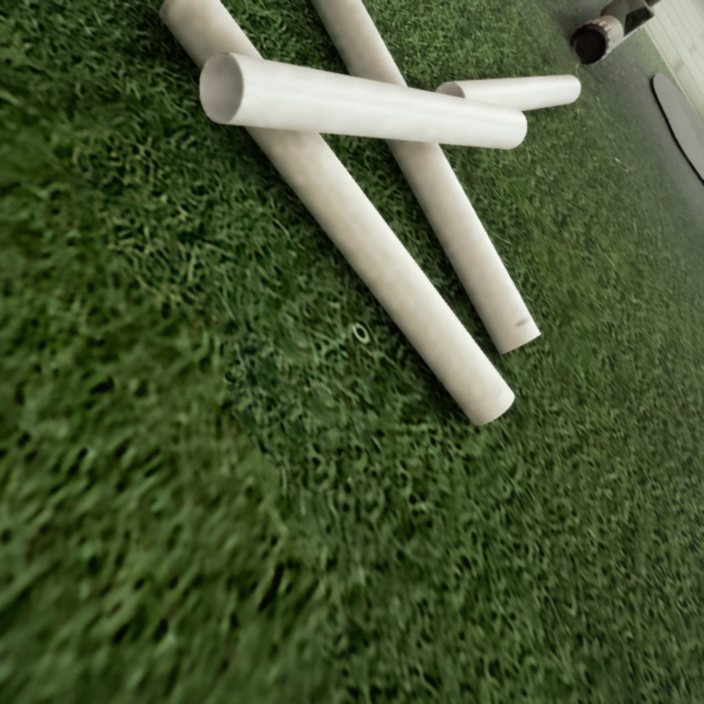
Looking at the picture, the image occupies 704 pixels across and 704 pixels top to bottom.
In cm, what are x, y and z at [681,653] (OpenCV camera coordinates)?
(22.5, 20.6, 47.2)

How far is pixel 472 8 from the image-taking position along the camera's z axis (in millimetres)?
682

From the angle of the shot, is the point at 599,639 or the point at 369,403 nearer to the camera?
the point at 369,403

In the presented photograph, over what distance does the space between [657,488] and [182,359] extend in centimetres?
42.4

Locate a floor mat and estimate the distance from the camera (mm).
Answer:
(674, 115), 1200 mm

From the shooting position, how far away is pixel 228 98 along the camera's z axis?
321 mm

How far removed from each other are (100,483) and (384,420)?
6.20 inches

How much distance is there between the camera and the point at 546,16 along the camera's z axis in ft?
2.801

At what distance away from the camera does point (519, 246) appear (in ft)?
1.805

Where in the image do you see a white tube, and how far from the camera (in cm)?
[380,249], 36.9 cm

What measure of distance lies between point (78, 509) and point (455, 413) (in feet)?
0.757

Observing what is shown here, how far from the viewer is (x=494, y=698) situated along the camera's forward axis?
12.89 inches

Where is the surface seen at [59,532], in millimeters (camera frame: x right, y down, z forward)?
(-94, 58, 221)

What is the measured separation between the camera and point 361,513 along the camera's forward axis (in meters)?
0.317

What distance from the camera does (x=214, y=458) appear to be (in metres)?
0.274

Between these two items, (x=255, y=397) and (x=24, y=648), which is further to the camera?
(x=255, y=397)

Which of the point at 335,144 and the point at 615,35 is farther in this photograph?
the point at 615,35

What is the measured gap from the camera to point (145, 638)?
22.6cm

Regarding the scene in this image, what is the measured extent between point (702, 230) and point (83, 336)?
0.990 m
